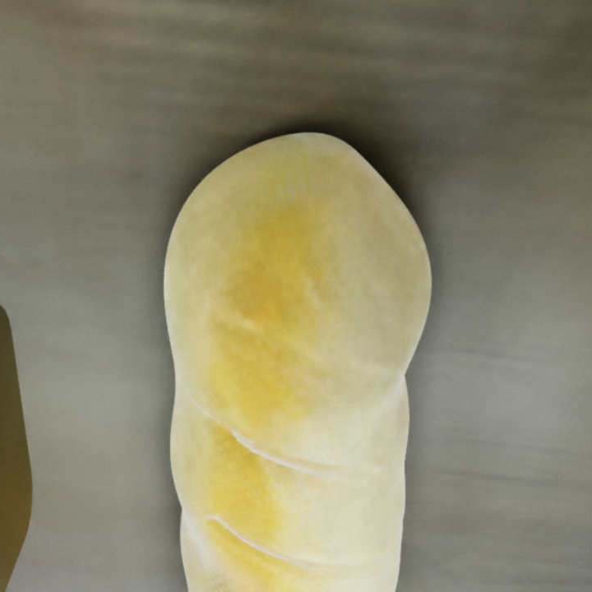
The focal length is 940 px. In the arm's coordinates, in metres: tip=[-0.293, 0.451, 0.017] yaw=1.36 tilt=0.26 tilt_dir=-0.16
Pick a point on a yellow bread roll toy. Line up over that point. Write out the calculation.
Yellow bread roll toy: at (264, 308)
Where the gripper would land: (345, 268)
Offset right in the picture ≈ -0.009 m
Offset up in the picture ≈ -0.003 m
Picture right, in the arm's axes = (cos(yaw), sin(yaw)) = (cos(1.36), sin(1.36)) = (0.209, 0.978)
Picture up, in the arm's axes = (-sin(yaw), cos(yaw)) = (-0.978, 0.209)
Move = offset right * picture right + offset up * picture up = -0.009 * (0.209, 0.978) + (-0.003) * (-0.978, 0.209) = (0.001, -0.009) m
Goal = tip + move = (-0.293, 0.451) + (0.001, -0.009) = (-0.292, 0.442) m
Length of the move = sqrt(0.001^2 + (-0.009)^2) = 0.009 m
Lined up already (within 0.02 m)? 0.009 < 0.02, so yes
